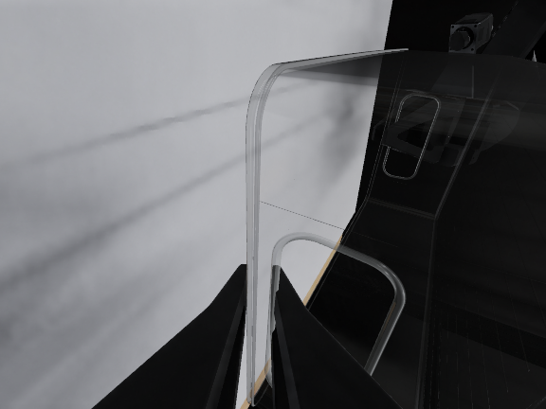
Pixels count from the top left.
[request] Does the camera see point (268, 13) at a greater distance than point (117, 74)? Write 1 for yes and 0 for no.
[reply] 1
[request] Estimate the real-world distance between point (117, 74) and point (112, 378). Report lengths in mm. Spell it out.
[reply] one hundred thirty-four millimetres
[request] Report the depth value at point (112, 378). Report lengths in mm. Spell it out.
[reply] one hundred twenty-five millimetres
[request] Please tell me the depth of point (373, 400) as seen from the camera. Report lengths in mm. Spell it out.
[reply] forty-five millimetres
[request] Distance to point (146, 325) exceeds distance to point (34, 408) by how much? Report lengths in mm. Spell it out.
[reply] forty millimetres
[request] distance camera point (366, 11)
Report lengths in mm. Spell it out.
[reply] three hundred thirty-two millimetres
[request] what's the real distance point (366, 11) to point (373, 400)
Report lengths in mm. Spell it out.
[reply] four hundred two millimetres
